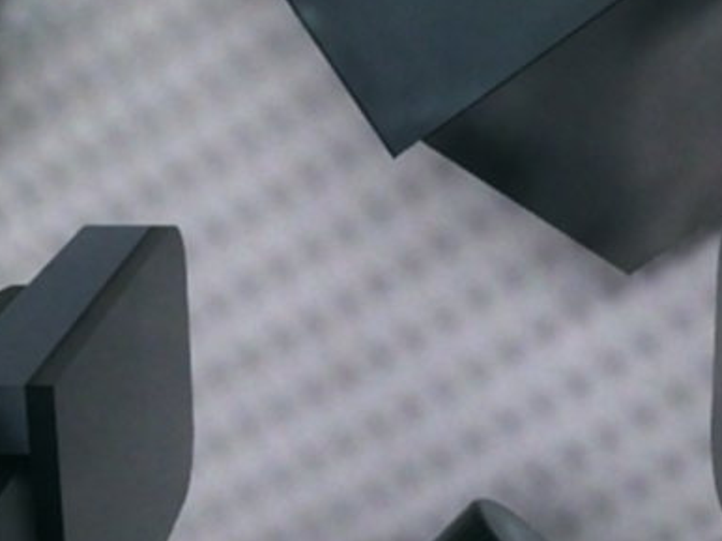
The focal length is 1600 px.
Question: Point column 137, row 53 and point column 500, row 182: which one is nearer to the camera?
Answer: Point column 500, row 182.

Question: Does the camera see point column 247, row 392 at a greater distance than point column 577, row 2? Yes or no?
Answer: Yes.

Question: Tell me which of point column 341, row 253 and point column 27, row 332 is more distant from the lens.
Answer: Point column 341, row 253.

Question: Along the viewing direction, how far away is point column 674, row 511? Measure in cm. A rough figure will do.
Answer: About 30 centimetres.

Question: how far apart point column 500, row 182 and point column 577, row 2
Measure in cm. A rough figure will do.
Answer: About 3 centimetres.

